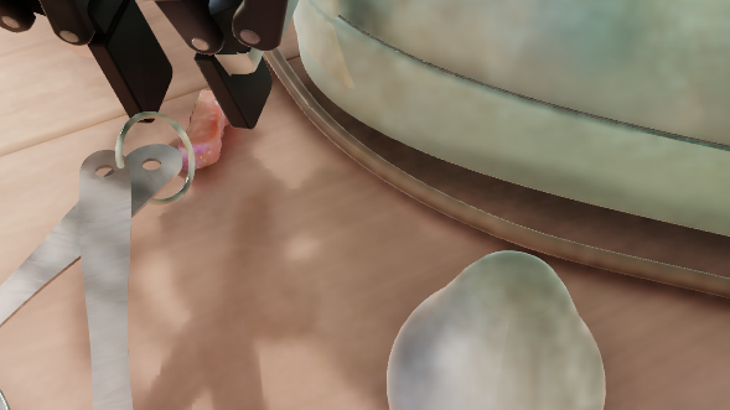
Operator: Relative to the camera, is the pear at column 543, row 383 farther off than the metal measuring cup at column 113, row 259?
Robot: no
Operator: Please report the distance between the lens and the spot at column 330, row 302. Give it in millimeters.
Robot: 321 mm
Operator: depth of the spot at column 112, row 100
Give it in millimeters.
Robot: 385 mm
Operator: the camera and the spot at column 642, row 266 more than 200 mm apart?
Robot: yes
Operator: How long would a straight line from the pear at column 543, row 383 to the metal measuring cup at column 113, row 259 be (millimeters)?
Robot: 113 mm
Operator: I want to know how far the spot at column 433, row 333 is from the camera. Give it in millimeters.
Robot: 252 mm
